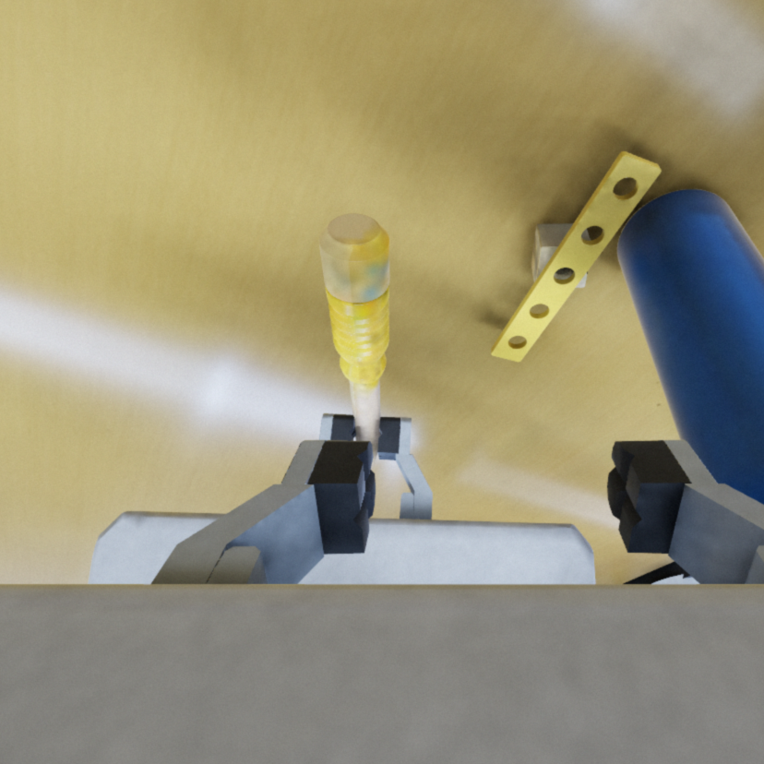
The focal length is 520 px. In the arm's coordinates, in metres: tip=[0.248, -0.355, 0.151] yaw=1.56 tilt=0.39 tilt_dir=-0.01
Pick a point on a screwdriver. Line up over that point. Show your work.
Screwdriver: pixel (361, 275)
Spot straight below the gripper: (473, 98)
Gap right in the picture ≈ -0.038 m
Gap up in the picture ≈ 0.001 m
Picture right, in the arm's axes = (cos(yaw), sin(yaw)) = (cos(1.56), sin(1.56)) = (0.011, 1.000)
Picture up, in the arm's axes = (-sin(yaw), cos(yaw)) = (-1.000, 0.011)
Move = gap right × picture right + gap up × picture up = -0.038 × (0.011, 1.000) + 0.001 × (-1.000, 0.011) = (-0.001, -0.038) m
New position = tip + move = (0.248, -0.355) + (-0.001, -0.038) = (0.247, -0.393) m
Distance to move = √((-0.001)² + (-0.038)²) = 0.038 m
Already lined up (within 0.02 m)? 0.038 ≥ 0.02, so no
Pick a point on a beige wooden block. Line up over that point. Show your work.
Beige wooden block: pixel (546, 249)
Spot straight below the gripper: (473, 98)
Gap right in the picture ≈ 0.044 m
Gap up in the picture ≈ -0.074 m
Picture right, in the arm's axes = (cos(yaw), sin(yaw)) = (cos(1.56), sin(1.56)) = (0.011, 1.000)
Picture up, in the arm's axes = (-sin(yaw), cos(yaw)) = (-1.000, 0.011)
Move = gap right × picture right + gap up × picture up = 0.044 × (0.011, 1.000) + (-0.074) × (-1.000, 0.011) = (0.074, 0.043) m
New position = tip + move = (0.248, -0.355) + (0.074, 0.043) = (0.322, -0.312) m
Distance to move = √(0.074² + 0.043²) = 0.086 m
Already lined up (within 0.02 m)? 0.086 ≥ 0.02, so no
